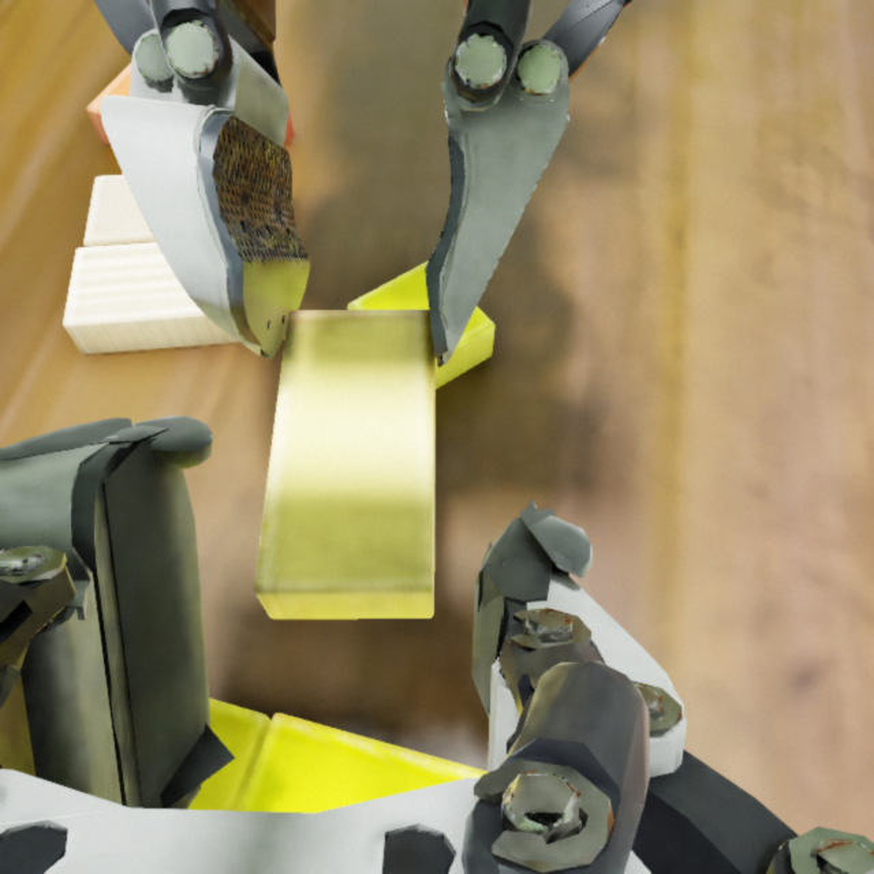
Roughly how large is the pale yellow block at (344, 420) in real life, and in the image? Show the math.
True span ≈ 6.1 cm
Edge pixels: (343, 618), (346, 310)
Apparent span = √((346 − 343)² + (618 − 310)²) = 308 px
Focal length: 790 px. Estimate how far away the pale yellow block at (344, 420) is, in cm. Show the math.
Depth = focal length × true span ÷ apparent span = 790 × 6.1 ÷ 308 = 15.6 cm
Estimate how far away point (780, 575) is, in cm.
19.7
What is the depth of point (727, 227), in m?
0.257
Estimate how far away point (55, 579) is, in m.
0.079
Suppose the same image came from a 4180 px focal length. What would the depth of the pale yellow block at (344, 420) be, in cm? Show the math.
Depth = focal length × true span ÷ apparent span = 4180 × 6.1 ÷ 308 = 82.8 cm
